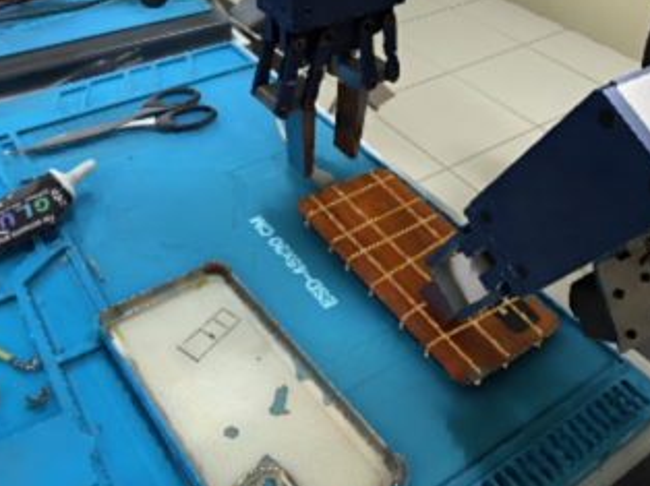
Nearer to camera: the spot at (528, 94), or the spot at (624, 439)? The spot at (624, 439).
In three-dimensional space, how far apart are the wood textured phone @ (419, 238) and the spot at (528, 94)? 195.1 cm.
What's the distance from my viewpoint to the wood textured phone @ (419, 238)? 40.2 cm.
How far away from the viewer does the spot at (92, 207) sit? 42.7 cm.
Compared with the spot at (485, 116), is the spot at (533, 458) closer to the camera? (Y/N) Y.
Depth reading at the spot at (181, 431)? 30.9 cm.
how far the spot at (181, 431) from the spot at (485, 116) 191.1 cm.
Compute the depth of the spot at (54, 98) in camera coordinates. 51.9 cm.
